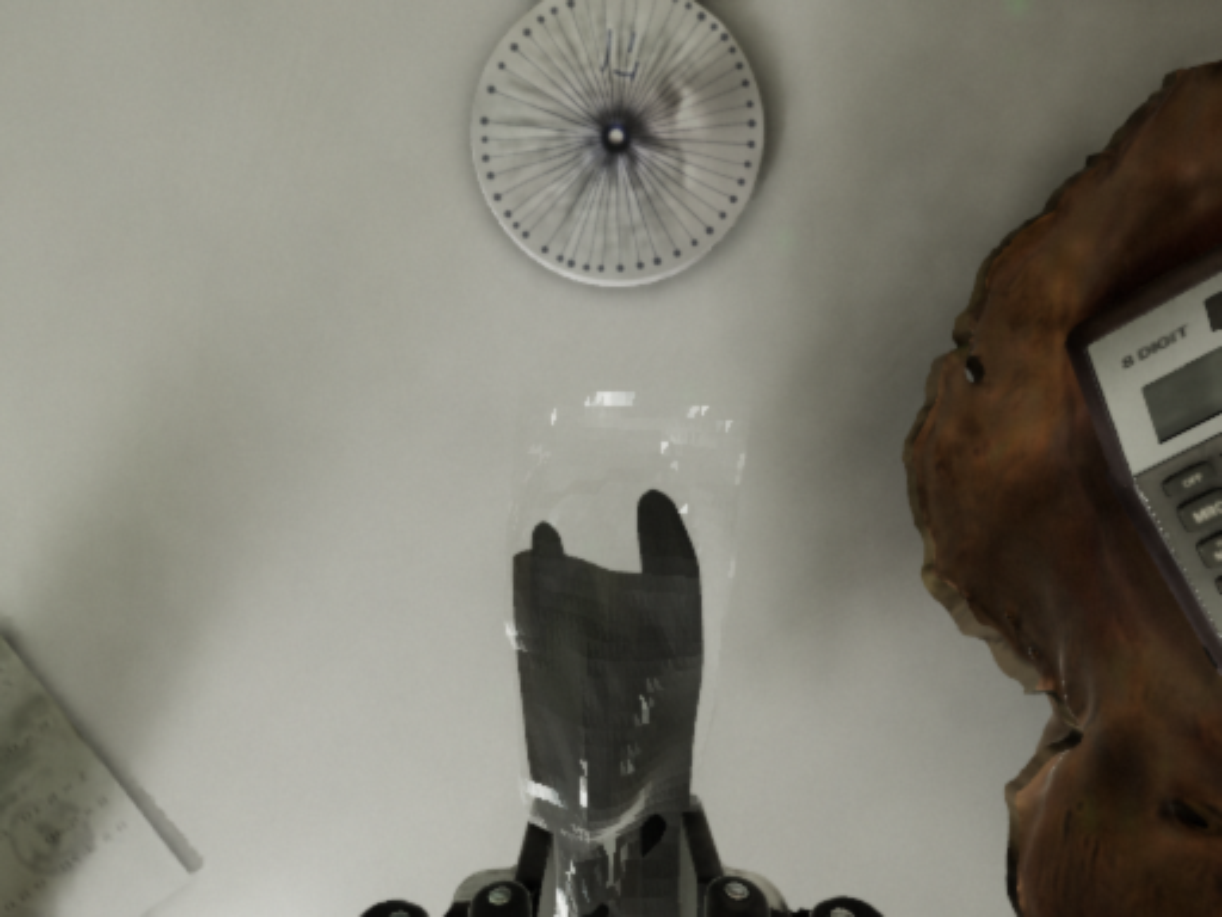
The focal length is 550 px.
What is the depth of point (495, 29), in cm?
20.0
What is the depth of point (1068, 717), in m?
0.157
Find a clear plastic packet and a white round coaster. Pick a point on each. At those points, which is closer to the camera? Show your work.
Clear plastic packet: at (631, 579), depth ≈ 11.9 cm
White round coaster: at (655, 168), depth ≈ 19.5 cm
Compare the depths: 11.9 < 19.5
Closer to the camera: clear plastic packet
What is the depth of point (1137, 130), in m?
0.145
